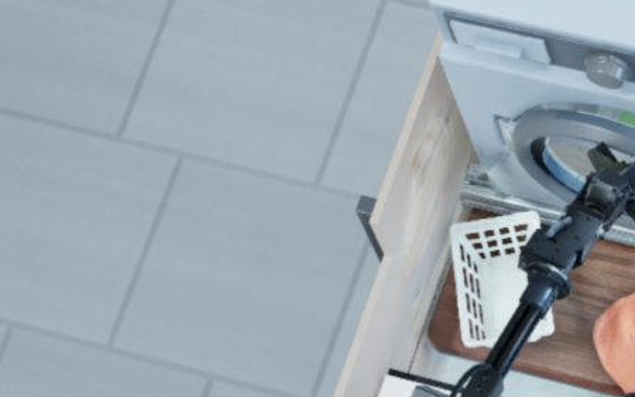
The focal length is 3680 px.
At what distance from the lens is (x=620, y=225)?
396.9 centimetres

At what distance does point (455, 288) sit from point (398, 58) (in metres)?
1.15

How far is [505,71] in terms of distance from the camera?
3.77 m

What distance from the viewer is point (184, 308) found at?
5117 millimetres

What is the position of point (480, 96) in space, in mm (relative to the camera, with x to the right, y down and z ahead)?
(170, -106, 3847)

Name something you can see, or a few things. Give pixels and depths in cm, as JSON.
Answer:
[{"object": "washing machine soap drawer", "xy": [469, 31], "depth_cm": 372.5}, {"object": "white basket", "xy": [491, 276], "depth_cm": 409.1}, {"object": "orange cloth", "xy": [634, 324], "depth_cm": 402.9}]

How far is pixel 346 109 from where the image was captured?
5191mm

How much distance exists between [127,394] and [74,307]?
0.16m

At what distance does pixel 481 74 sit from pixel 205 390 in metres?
1.37

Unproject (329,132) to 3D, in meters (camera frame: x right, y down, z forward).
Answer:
(0.017, -0.093, 5.182)

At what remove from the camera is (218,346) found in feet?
16.68

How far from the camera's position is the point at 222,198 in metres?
5.17

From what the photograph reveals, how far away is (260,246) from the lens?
5132 mm

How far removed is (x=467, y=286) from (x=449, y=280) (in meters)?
0.05

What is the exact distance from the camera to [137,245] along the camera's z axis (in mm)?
5171
